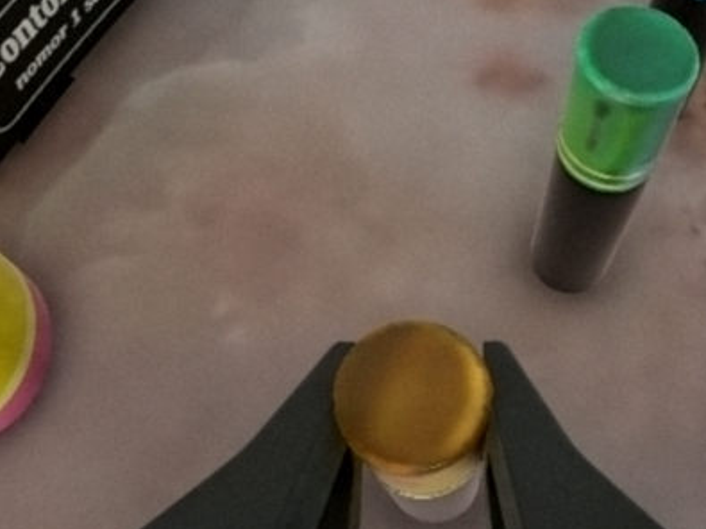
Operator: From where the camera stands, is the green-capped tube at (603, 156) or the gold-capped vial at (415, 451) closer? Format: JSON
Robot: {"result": "gold-capped vial"}
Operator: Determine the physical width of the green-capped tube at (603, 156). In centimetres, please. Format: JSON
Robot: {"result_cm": 1.8}
